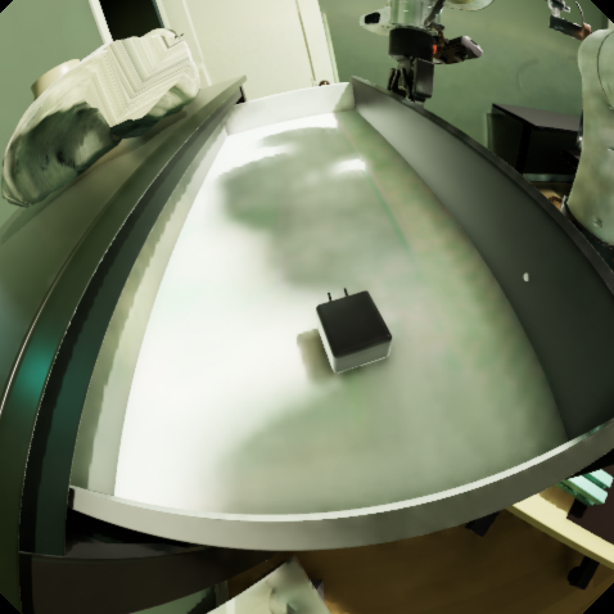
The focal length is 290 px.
the surface at <113, 192> depth estimate: 12.5 centimeters
viewer distance to the black charger at <339, 329>: 17.8 centimeters
depth of the towel at <57, 120>: 13.5 centimeters
nearer the camera, the surface at <393, 585> or the surface at <320, 463>: The surface at <320, 463>
the surface at <438, 86> depth estimate: 139.9 centimeters
the surface at <53, 99> z-depth: 12.3 centimeters
distance from the black charger at <339, 329> to the towel at <57, 120>: 28.0 centimeters
